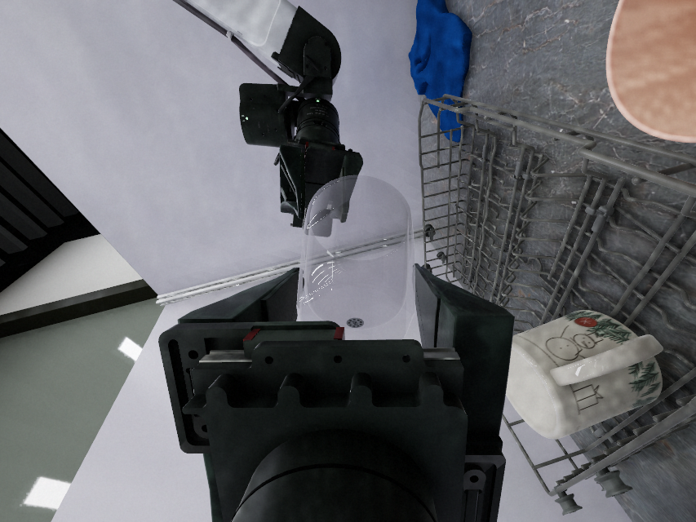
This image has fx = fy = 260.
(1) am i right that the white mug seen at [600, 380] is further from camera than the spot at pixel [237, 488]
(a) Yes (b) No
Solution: a
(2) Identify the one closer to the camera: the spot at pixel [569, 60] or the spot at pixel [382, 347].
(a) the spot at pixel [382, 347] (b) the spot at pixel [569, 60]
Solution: a
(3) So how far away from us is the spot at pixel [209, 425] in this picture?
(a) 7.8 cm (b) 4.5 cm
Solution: a
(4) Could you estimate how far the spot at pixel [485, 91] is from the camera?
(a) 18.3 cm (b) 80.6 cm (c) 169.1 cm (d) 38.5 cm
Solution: d
